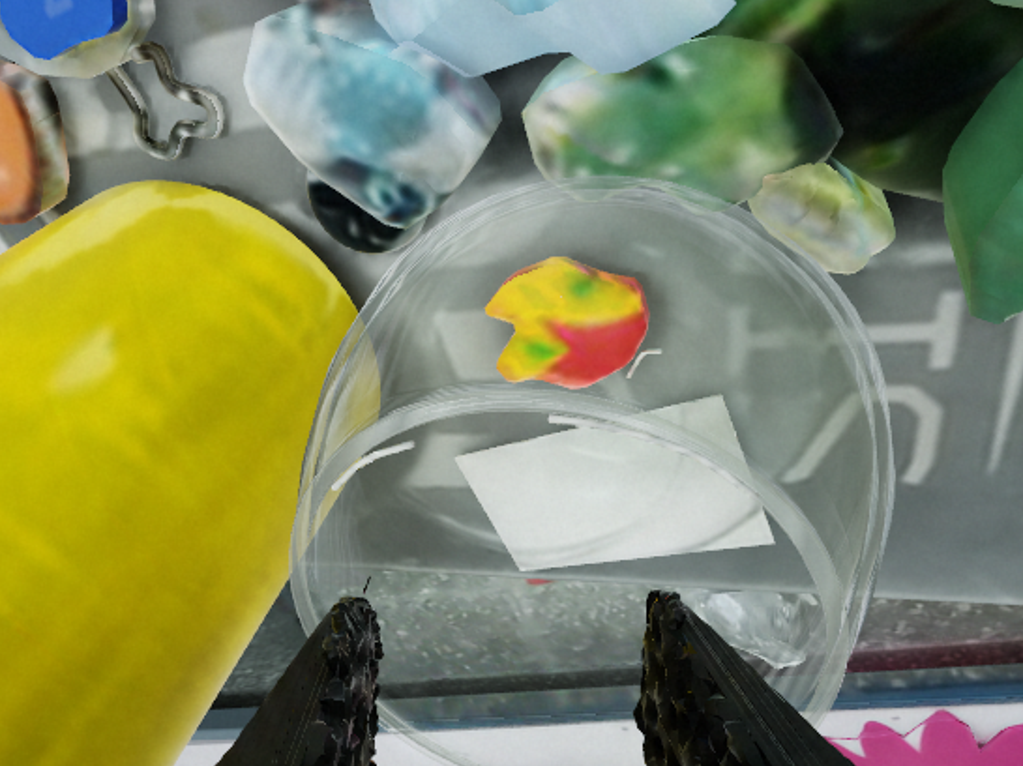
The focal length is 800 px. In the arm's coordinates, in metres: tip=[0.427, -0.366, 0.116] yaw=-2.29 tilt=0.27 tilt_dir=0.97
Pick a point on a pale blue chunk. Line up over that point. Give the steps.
Pale blue chunk: at (379, 158)
Where the gripper would land: (579, 372)
Error right in the picture ≈ -0.031 m
Error up in the picture ≈ 0.043 m
Picture right, in the arm's axes = (cos(yaw), sin(yaw)) = (cos(-2.29), sin(-2.29)) = (-0.659, -0.752)
Picture up, in the arm's axes = (-sin(yaw), cos(yaw)) = (0.752, -0.659)
Move = error right · picture right + error up · picture up = -0.031 · (-0.659, -0.752) + 0.043 · (0.752, -0.659) = (0.053, -0.005) m
New position = tip + move = (0.427, -0.366) + (0.053, -0.005) = (0.480, -0.371) m
Length of the move = √(0.053² + (-0.005)²) = 0.053 m
Lined up before the move (within 0.02 m)? 0.053 ≥ 0.02, so no
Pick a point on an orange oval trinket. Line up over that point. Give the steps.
Orange oval trinket: at (10, 141)
Where the gripper would land: (579, 372)
Error right in the picture ≈ -0.116 m
Error up in the picture ≈ 0.033 m
Picture right, in the arm's axes = (cos(yaw), sin(yaw)) = (cos(-2.29), sin(-2.29)) = (-0.659, -0.752)
Picture up, in the arm's axes = (-sin(yaw), cos(yaw)) = (0.752, -0.659)
Move = error right · picture right + error up · picture up = -0.116 · (-0.659, -0.752) + 0.033 · (0.752, -0.659) = (0.101, 0.065) m
New position = tip + move = (0.427, -0.366) + (0.101, 0.065) = (0.528, -0.301) m
Length of the move = √(0.101² + 0.065²) = 0.120 m
Lined up before the move (within 0.02 m)? 0.120 ≥ 0.02, so no
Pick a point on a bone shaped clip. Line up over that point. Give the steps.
Bone shaped clip: at (126, 87)
Where the gripper would land: (579, 372)
Error right in the picture ≈ -0.091 m
Error up in the picture ≈ 0.043 m
Picture right, in the arm's axes = (cos(yaw), sin(yaw)) = (cos(-2.29), sin(-2.29)) = (-0.659, -0.752)
Picture up, in the arm's axes = (-sin(yaw), cos(yaw)) = (0.752, -0.659)
Move = error right · picture right + error up · picture up = -0.091 · (-0.659, -0.752) + 0.043 · (0.752, -0.659) = (0.092, 0.040) m
New position = tip + move = (0.427, -0.366) + (0.092, 0.040) = (0.519, -0.326) m
Length of the move = √(0.092² + 0.040²) = 0.100 m
Lined up before the move (within 0.02 m)? 0.100 ≥ 0.02, so no
